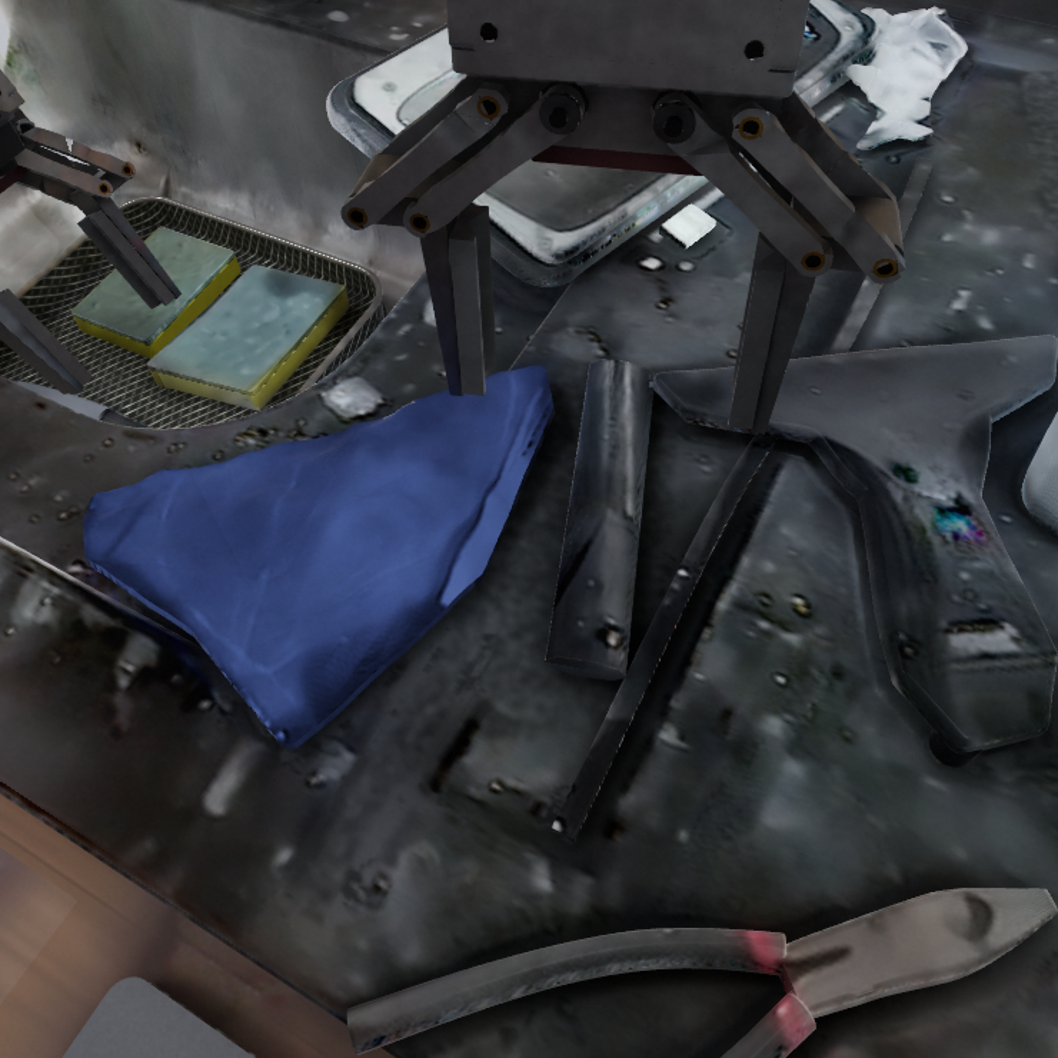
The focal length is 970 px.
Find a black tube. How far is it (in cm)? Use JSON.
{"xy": [615, 385], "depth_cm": 39.1}
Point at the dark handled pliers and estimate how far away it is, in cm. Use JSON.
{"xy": [920, 948], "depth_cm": 26.6}
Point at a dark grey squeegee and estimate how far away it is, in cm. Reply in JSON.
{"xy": [950, 575], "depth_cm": 33.2}
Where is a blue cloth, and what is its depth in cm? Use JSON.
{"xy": [250, 564], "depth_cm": 35.6}
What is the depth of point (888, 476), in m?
0.357
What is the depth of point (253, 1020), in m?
1.089
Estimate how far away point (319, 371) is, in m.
0.650
